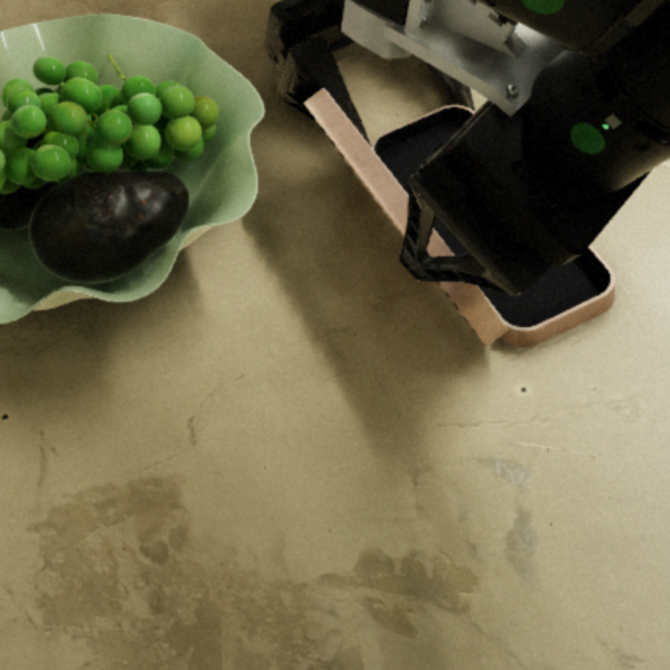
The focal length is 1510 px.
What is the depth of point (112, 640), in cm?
71.3
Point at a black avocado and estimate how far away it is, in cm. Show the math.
Pixel: (84, 242)
Endpoints: (28, 229), (182, 224)
Apparent span = sqrt((182 - 28)**2 + (229 - 224)**2) = 154 px
Actual span ~ 8.4 cm
Distance from the camera = focal length * actual span / apparent span = 1510 * 8.4 / 154 = 82.4 cm
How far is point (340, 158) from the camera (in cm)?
89.3
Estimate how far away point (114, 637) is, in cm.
71.4
